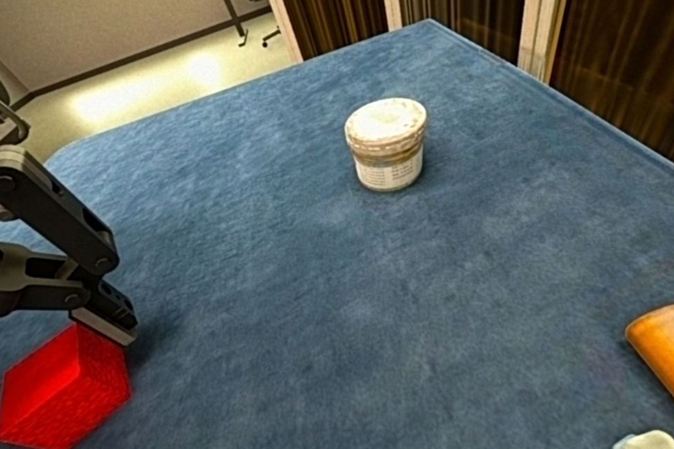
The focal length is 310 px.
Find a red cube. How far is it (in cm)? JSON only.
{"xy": [69, 374], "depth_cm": 14.2}
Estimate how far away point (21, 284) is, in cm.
12.1
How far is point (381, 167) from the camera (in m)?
0.205
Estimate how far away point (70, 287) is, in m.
0.133
